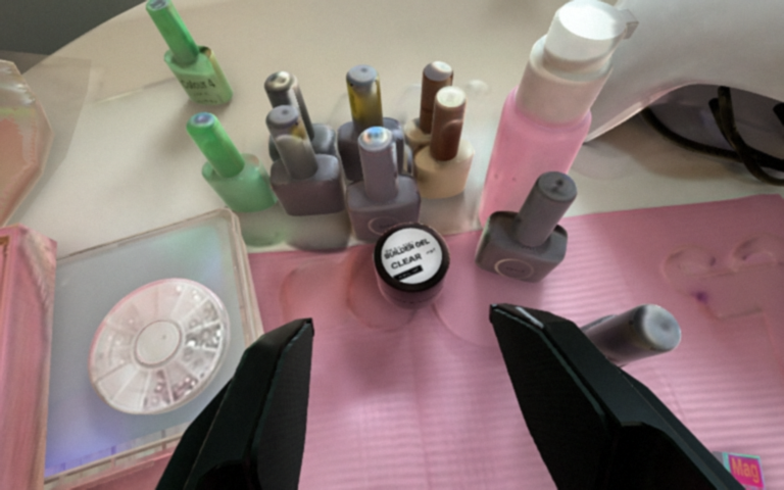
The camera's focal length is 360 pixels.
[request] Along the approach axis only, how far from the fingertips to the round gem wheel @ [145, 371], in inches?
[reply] 1.5 in
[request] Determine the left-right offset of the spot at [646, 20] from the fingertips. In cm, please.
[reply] 13.7 cm to the right
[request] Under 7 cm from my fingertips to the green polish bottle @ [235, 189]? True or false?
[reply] false
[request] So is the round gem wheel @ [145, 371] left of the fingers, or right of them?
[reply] left
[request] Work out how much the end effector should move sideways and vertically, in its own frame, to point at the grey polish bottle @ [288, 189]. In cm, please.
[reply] 5.2 cm to the left / 1.6 cm up
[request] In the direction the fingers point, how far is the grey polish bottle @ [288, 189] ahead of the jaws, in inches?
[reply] 4.0 in
